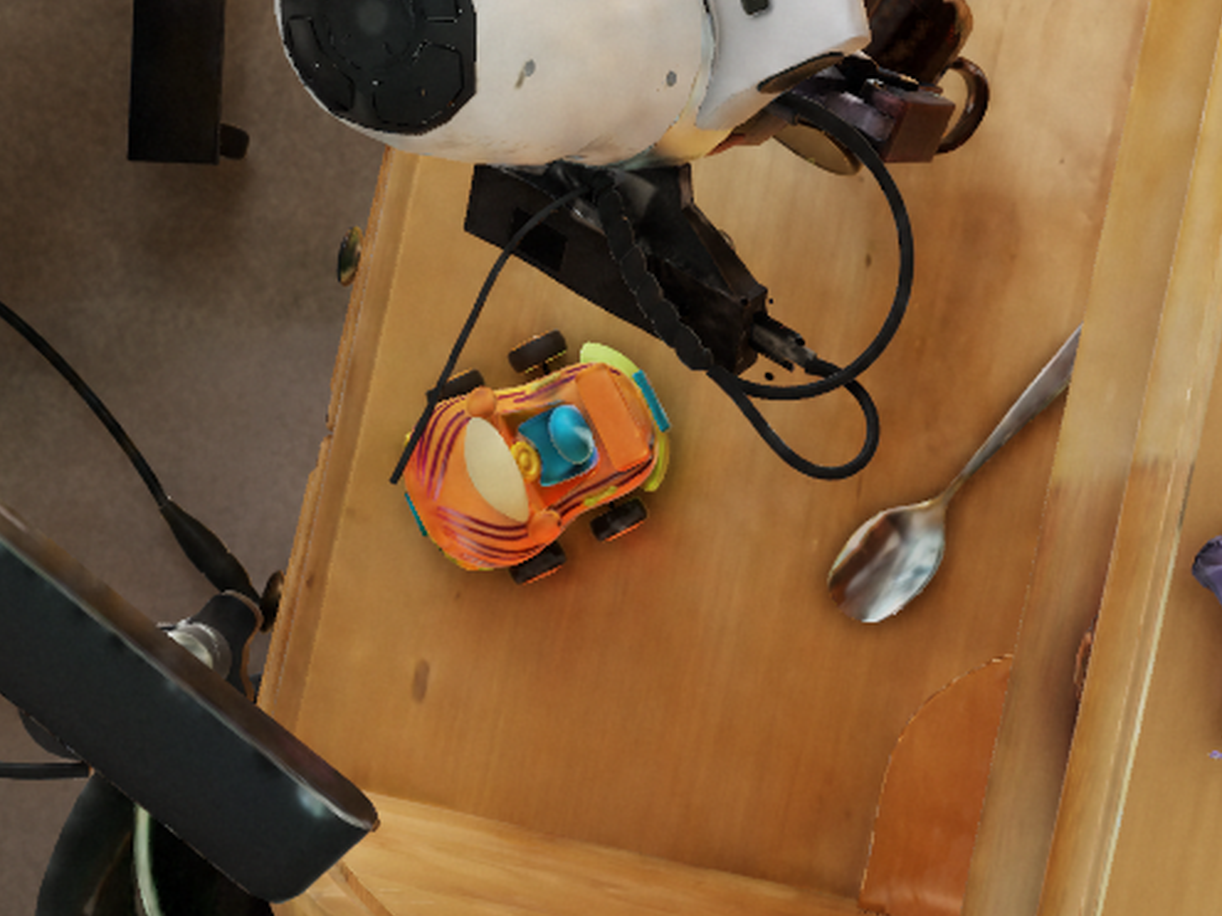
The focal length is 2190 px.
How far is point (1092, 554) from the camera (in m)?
0.656
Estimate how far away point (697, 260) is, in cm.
81.3
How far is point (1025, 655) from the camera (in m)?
0.662
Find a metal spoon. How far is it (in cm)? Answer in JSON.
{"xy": [860, 574], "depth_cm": 102.3}
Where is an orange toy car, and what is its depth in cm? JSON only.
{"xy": [529, 445], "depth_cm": 100.7}
